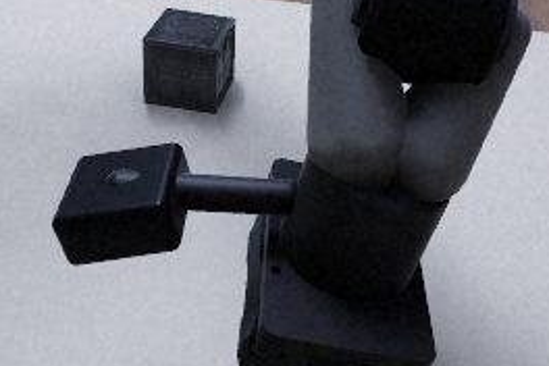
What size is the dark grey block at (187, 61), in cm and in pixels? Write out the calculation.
Actual span ≈ 7.3 cm
Opposite edges: (180, 108), (195, 12)
Span in pixels = √((195 − 180)² + (108 − 12)²) = 97 px
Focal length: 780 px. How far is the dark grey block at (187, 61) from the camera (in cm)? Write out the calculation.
Depth = focal length × actual span ÷ span in pixels = 780 × 7.3 ÷ 97 = 58.7 cm
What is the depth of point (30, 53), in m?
0.610
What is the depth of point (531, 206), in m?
0.523
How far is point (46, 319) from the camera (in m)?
0.394
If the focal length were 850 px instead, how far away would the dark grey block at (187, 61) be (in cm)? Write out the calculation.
Depth = focal length × actual span ÷ span in pixels = 850 × 7.3 ÷ 97 = 64.0 cm
